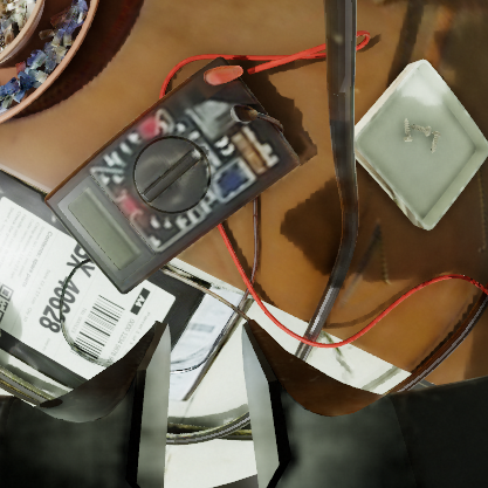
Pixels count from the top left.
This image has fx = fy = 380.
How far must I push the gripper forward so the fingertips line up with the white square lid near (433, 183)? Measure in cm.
Estimated 10.4 cm.
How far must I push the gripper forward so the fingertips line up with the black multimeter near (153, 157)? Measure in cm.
Estimated 9.0 cm.
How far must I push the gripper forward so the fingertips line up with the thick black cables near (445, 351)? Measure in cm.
Estimated 3.1 cm.
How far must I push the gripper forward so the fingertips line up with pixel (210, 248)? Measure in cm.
Estimated 8.4 cm.
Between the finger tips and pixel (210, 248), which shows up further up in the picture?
In the picture, pixel (210, 248) appears further up.
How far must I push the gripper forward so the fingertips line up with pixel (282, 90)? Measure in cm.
Estimated 13.3 cm.
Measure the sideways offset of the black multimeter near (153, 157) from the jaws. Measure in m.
0.023 m left.
